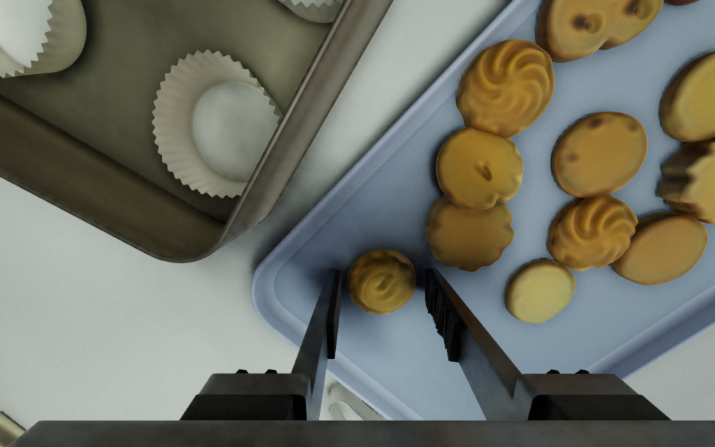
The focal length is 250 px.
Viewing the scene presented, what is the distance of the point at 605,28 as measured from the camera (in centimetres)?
11.1

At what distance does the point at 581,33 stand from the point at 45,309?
34.2cm

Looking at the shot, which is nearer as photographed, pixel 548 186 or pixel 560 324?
pixel 548 186

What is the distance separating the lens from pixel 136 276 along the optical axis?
0.525 feet

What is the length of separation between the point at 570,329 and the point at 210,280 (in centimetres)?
23.6

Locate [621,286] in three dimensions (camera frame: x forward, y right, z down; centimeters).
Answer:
(15.6, 16.4, 3.9)

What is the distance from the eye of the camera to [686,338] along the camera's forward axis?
0.505 ft

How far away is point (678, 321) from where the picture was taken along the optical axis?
0.160 metres

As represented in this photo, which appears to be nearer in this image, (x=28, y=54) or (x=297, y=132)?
(x=297, y=132)

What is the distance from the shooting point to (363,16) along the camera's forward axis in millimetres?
92

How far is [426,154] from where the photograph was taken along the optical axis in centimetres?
13.5

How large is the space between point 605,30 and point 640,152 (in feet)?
0.201

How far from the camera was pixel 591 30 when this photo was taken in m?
0.113

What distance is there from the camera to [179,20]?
0.392 ft

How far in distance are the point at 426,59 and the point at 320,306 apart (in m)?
0.131

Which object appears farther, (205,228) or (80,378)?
(80,378)

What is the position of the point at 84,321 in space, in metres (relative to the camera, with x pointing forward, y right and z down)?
(0.169, -0.183, 0.066)
